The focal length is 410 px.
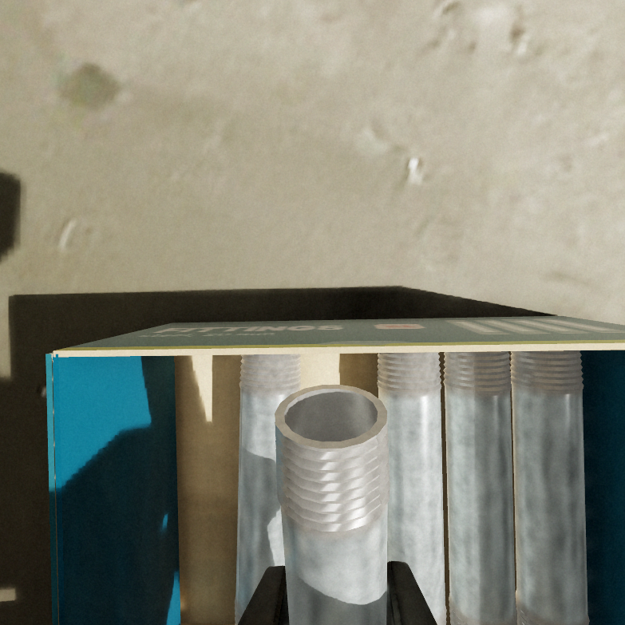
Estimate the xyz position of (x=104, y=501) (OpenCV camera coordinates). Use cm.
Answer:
(-5.1, 4.6, 10.3)

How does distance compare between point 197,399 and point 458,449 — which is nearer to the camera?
point 458,449

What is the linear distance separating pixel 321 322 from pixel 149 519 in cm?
7.8

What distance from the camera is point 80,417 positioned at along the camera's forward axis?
0.094m

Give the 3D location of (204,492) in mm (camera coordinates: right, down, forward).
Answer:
(-38, 64, 149)

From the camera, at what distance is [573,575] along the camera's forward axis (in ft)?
0.401

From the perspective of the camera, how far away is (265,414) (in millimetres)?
125

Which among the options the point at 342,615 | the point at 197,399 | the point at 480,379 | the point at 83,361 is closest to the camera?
the point at 342,615

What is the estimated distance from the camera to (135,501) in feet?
0.385

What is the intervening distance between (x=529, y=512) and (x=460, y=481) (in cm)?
2.2

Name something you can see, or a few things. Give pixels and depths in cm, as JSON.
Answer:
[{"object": "silver pipe", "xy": [489, 430], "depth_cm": 12.0}]

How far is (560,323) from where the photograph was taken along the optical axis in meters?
0.113

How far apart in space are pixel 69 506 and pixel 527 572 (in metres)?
0.129

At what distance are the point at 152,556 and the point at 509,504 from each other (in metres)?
0.108

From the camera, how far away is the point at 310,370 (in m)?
0.143

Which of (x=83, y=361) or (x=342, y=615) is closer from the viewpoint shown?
(x=342, y=615)

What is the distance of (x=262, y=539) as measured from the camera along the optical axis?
0.128m

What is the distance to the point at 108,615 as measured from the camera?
10.6 cm
